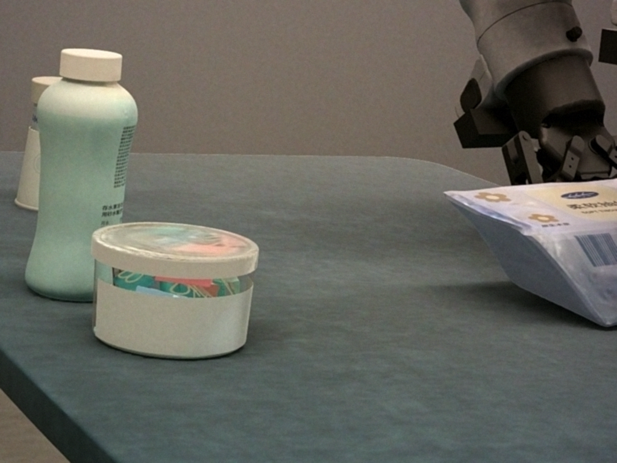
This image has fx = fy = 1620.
Q: Which is farther away in this picture, pixel (119, 125) or pixel (22, 188)?
A: pixel (22, 188)
Q: Which sits further from the lens, pixel (485, 11) or the yogurt drink bottle seen at (83, 193)?
A: pixel (485, 11)
Q: Say the depth of pixel (79, 126). Report lengths in centimetres.
A: 107.6 cm
Q: Checking: how far is pixel (139, 311) from my camera right now (centimetres)?
A: 98.8 cm
Q: What's the z-distance of pixel (115, 102) from the camera (centimetres)?
A: 108.4 cm
Q: camera to pixel (510, 240) distance pls
Report lengths in centimetres.
A: 119.0 cm
Q: Next, the distance between the yogurt drink bottle seen at (83, 193) and pixel (119, 125). Report lengths in centimetres.
A: 5.2 cm
